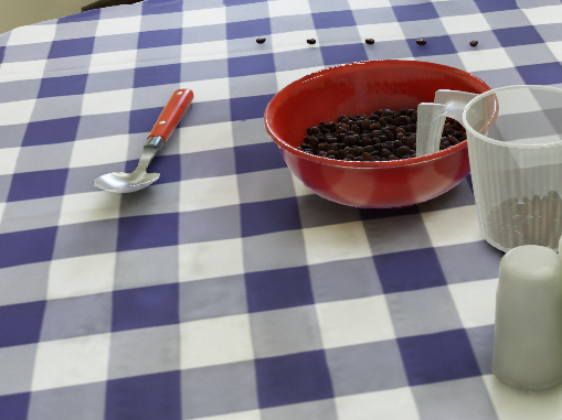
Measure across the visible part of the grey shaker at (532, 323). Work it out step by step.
True size ≈ 7.8 cm
Endpoints: (532, 244), (532, 392)
Size in the image = 392 - 244 = 148 px
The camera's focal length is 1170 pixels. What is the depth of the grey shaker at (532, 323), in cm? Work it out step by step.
Distance from the camera = focal length × true size / size in the image = 1170 × 7.8 / 148 = 61.7 cm
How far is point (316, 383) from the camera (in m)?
0.64
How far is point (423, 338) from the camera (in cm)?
66.7
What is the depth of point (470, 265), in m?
0.73
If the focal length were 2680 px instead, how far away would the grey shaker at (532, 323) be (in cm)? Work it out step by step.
Distance from the camera = focal length × true size / size in the image = 2680 × 7.8 / 148 = 141.2 cm
